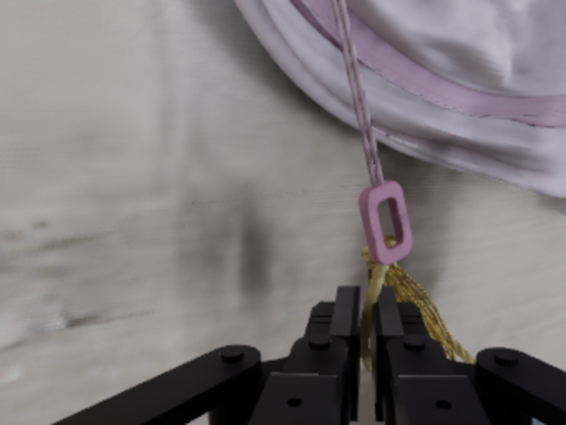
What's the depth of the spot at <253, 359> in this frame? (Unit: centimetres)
10.9 cm
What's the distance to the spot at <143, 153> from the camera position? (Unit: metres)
0.181 m
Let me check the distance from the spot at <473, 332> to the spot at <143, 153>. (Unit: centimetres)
22.5 cm
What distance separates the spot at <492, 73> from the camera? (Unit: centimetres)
16.6 cm
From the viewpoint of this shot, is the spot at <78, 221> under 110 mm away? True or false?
False
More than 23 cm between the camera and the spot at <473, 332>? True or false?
True
